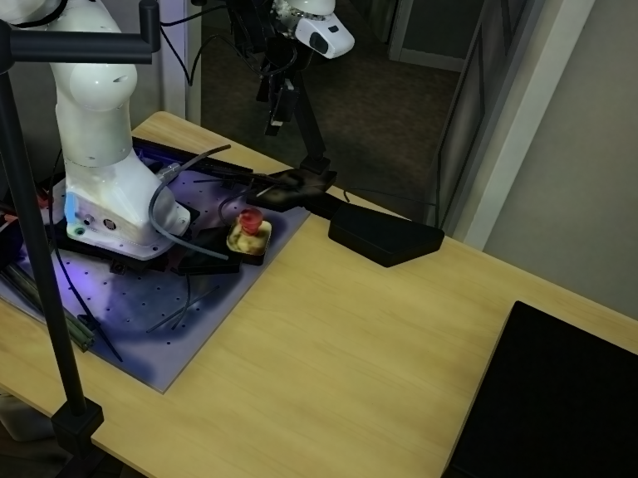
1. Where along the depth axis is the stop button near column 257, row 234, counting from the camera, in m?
1.18 meters
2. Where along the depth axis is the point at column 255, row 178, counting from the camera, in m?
1.32 meters
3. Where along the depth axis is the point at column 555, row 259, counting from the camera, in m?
1.97 meters
